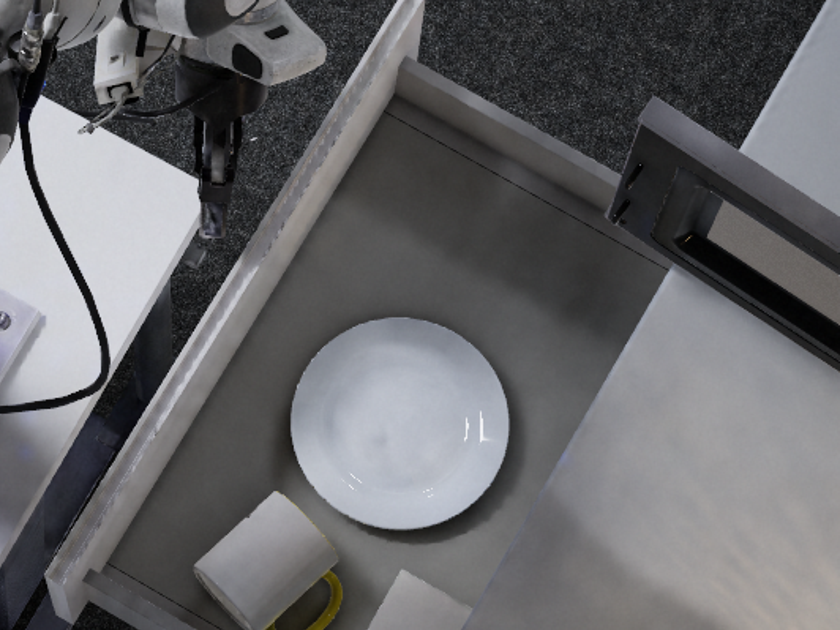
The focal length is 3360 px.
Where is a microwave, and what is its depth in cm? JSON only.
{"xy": [791, 234], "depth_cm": 253.0}
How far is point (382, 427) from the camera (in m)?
2.917
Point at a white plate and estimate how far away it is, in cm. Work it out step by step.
Position in the image: (417, 444)
Opposite edges: (323, 347), (476, 500)
Apparent span = sqrt((476 - 323)^2 + (500 - 347)^2) = 216 px
Physical span: about 18.9 cm
Depth = focal length * physical span / apparent span = 3360 * 18.9 / 216 = 294.0 cm
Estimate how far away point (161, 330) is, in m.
3.200
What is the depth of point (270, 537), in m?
2.810
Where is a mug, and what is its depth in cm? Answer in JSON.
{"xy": [286, 553], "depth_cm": 280.8}
